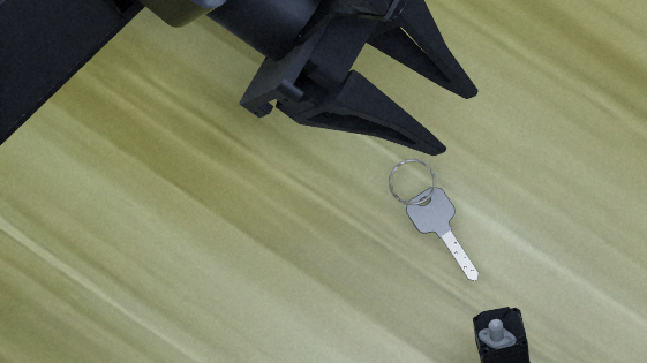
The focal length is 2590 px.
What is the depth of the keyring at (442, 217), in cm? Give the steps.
True span: about 2.4 cm
Opposite edges: (422, 232), (455, 208)
Span in pixels = sqrt((455 - 422)^2 + (232 - 208)^2) = 41 px
Depth = focal length * true span / span in pixels = 2590 * 2.4 / 41 = 151.6 cm
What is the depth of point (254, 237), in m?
1.538
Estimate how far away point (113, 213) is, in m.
1.542
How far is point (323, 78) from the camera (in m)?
1.331
